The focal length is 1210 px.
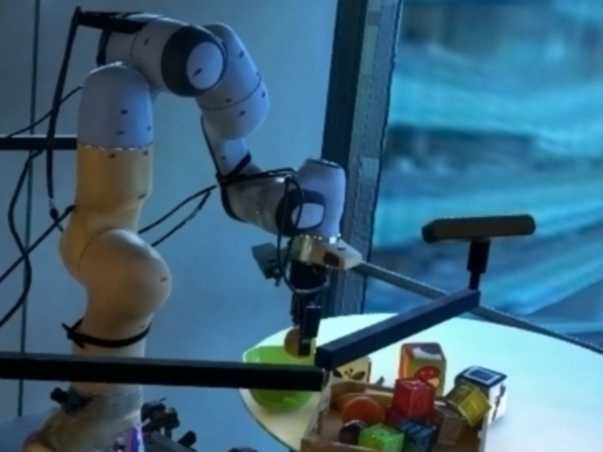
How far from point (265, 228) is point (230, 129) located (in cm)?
22.6

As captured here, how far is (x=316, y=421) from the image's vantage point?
2069 millimetres

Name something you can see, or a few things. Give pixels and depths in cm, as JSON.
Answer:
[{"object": "red cube", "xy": [411, 404], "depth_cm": 208.3}, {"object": "yellow cube", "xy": [467, 399], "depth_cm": 212.6}]

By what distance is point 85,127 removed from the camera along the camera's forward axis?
1.76 m

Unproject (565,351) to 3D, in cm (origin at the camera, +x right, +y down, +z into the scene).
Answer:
(58.8, 27.9, 266.0)

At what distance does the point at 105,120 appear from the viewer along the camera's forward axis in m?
1.74

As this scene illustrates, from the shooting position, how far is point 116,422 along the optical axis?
1.87 m

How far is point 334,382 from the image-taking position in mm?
2216

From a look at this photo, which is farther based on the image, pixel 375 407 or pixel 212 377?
pixel 375 407

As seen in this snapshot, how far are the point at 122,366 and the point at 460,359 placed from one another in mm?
1292

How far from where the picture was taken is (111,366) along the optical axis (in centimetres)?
137.7

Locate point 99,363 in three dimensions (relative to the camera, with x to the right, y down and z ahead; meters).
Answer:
(-0.227, 0.155, 1.375)

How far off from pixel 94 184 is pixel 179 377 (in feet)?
1.55

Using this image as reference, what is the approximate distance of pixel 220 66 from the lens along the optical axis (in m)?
1.77

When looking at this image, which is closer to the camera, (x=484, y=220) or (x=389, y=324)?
(x=389, y=324)

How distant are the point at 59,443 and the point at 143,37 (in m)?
0.62

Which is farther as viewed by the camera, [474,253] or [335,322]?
[335,322]

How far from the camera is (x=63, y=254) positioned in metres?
1.88
